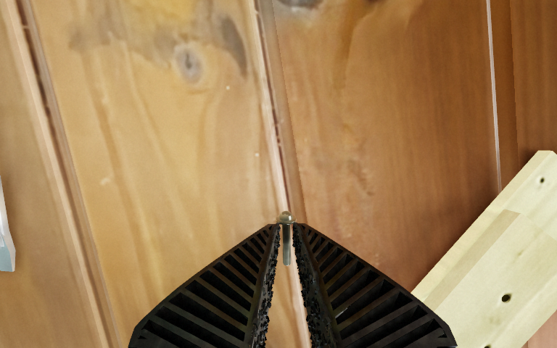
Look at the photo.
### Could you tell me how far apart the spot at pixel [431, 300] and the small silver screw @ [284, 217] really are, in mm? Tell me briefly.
approx 105mm

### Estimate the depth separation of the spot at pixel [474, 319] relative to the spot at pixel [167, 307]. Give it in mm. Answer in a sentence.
Depth difference is 69mm.

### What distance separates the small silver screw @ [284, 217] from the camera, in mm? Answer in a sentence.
Its depth is about 88mm.

